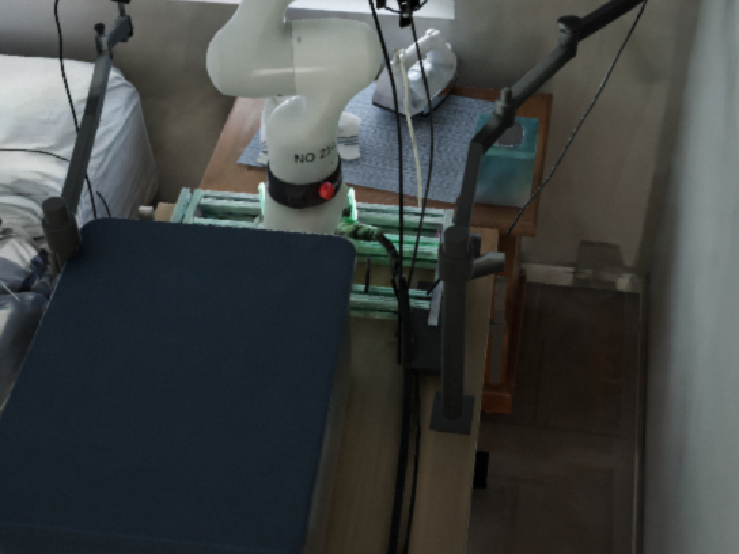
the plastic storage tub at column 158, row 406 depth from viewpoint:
1.44 meters
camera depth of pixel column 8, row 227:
2.19 meters
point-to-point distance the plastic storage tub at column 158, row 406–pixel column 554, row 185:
1.53 meters
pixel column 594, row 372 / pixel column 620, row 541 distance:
0.45 meters
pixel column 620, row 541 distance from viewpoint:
2.42 meters
